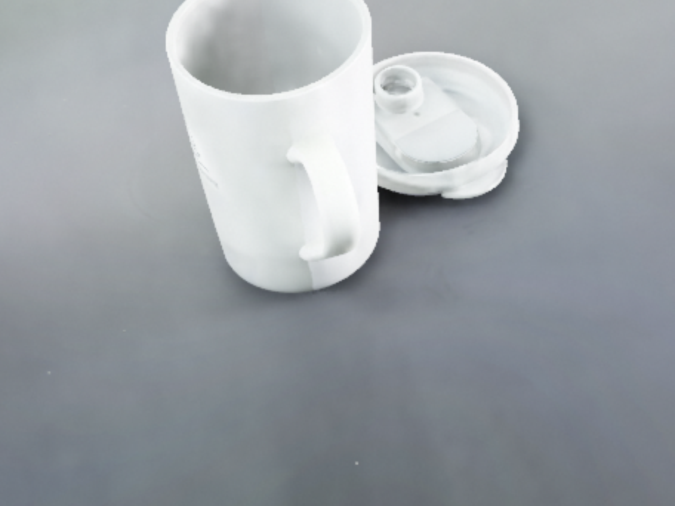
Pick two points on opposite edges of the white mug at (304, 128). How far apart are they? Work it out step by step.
Real size ~ 7.8 cm
Endpoints: (188, 133), (374, 126)
Apparent size = sqrt((374 - 188)**2 + (133 - 126)**2) = 186 px
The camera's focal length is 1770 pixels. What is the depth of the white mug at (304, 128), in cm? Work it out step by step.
Distance = focal length * real size / apparent size = 1770 * 7.8 / 186 = 74.2 cm
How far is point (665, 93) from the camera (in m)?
0.882
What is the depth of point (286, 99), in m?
0.702
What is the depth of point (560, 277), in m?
0.794
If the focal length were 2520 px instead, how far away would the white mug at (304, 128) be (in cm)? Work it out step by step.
Distance = focal length * real size / apparent size = 2520 * 7.8 / 186 = 105.7 cm
